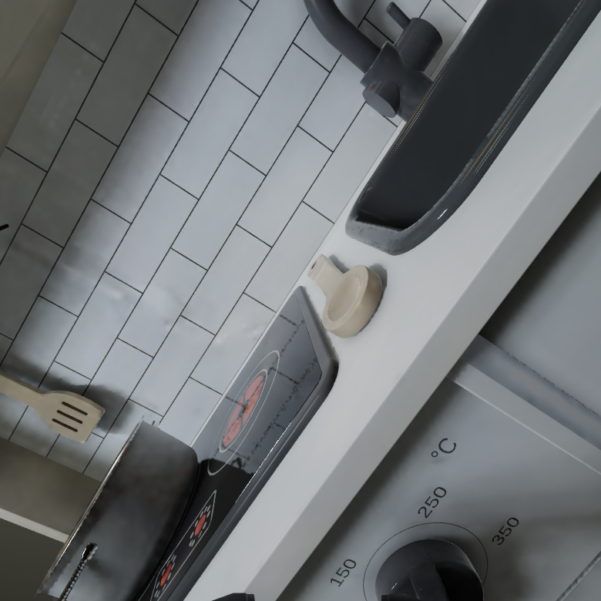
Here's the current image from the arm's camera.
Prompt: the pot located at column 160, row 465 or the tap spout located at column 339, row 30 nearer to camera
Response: pot

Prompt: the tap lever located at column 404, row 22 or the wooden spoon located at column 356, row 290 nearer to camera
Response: wooden spoon

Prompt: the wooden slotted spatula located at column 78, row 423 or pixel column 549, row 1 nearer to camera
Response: pixel column 549, row 1

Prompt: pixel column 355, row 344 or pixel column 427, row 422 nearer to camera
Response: pixel column 427, row 422

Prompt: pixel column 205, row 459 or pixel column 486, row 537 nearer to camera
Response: pixel column 486, row 537

